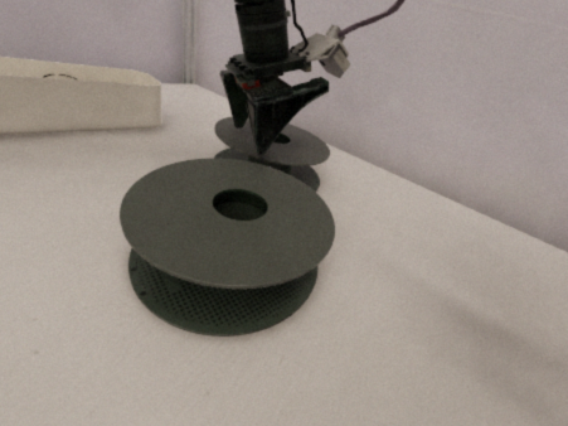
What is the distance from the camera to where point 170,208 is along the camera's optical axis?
0.234 metres

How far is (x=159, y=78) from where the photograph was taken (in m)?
0.847

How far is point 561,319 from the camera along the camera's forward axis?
0.315 m

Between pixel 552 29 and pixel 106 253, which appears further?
pixel 552 29

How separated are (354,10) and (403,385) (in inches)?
28.10

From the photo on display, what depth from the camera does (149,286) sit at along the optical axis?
9.54 inches

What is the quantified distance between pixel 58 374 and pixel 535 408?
1.267 feet

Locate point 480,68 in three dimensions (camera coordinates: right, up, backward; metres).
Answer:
(0.409, 0.297, -0.476)

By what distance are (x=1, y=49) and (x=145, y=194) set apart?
641mm

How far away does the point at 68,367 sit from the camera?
7.43 inches

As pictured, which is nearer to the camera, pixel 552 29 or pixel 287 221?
pixel 287 221

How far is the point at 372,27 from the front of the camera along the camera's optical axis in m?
0.555

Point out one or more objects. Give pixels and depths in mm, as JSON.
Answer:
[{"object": "cream white tray", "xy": [13, 105], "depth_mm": 379}, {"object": "dark grey spool", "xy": [234, 237], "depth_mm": 221}]

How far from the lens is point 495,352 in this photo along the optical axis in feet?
0.841

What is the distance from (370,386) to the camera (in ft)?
0.688

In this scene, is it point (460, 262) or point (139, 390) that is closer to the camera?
point (139, 390)

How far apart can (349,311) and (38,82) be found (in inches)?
20.13

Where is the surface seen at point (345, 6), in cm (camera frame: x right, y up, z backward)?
(15.2, 48.5, -56.9)
